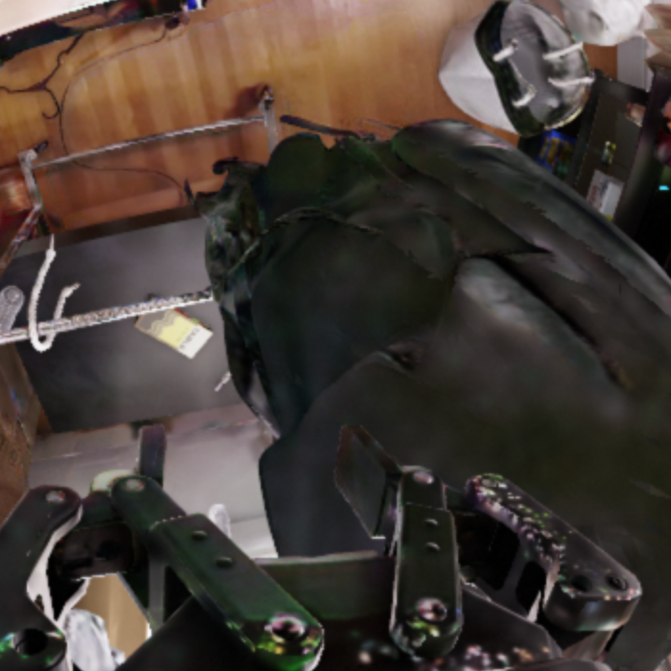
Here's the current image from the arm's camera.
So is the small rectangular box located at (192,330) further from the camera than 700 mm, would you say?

Yes.

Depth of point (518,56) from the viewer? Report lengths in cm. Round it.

138

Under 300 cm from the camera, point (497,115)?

Yes.

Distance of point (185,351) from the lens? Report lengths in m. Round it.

1.26

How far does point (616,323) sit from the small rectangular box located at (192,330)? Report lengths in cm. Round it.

105

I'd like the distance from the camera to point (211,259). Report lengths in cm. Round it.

79

